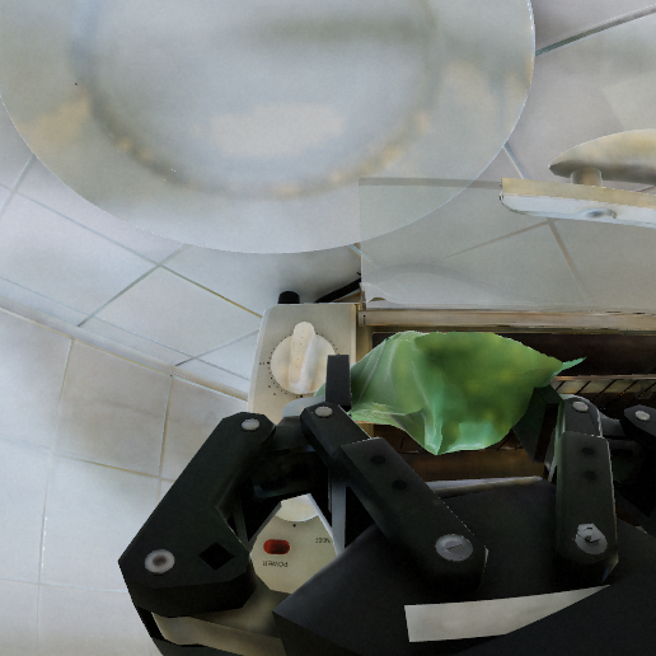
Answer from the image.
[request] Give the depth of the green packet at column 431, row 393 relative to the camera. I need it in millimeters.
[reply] Roughly 136mm from the viewpoint.
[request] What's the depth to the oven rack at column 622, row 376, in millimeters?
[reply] Roughly 281mm.
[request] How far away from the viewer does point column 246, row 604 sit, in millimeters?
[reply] About 74mm.
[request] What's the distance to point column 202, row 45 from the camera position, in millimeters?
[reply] About 162mm.
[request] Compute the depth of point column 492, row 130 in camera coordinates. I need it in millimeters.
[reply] 179mm, roughly.
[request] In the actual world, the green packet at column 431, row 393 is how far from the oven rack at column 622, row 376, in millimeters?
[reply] About 222mm apart.
